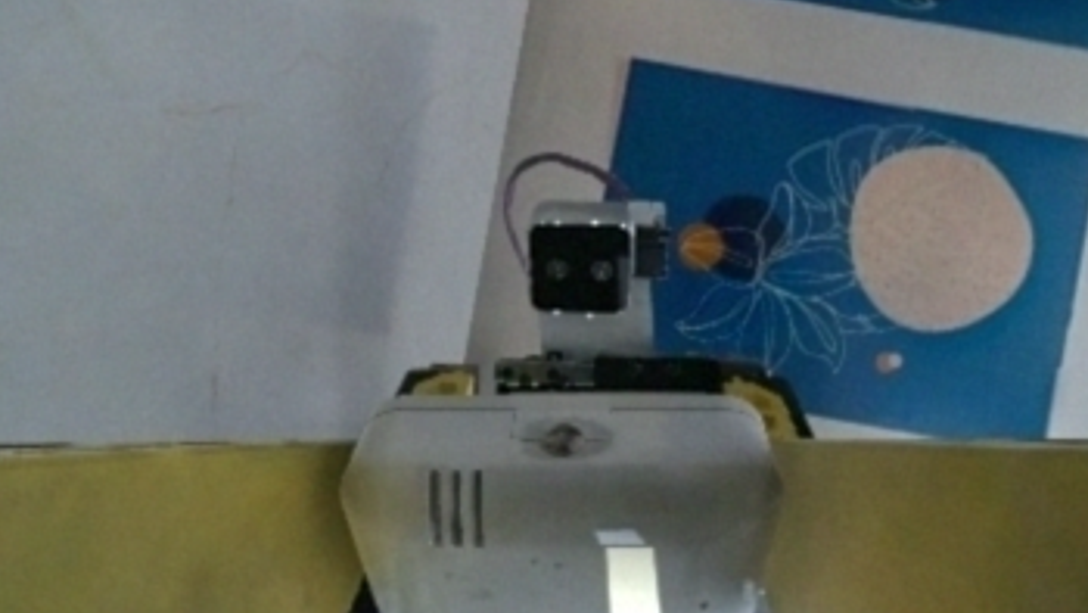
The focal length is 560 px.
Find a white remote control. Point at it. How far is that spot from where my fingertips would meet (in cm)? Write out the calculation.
Where the fingertips would meet: pixel (566, 483), depth ~ 8.7 cm
White remote control: pixel (508, 542), depth ~ 6.5 cm
Forward = object depth - fingertip depth = 6.5 - 8.7 = -2.2 cm
Right of the fingertips ~ -0.6 cm
Down from the fingertips ~ -0.1 cm
Distance = sqrt(forward**2 + right**2 + down**2) = sqrt((-2.2)**2 + (-0.6)**2 + (-0.1)**2) = 2.3 cm
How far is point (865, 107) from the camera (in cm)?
72.8
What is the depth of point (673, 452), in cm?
6.6
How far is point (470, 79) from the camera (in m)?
0.494
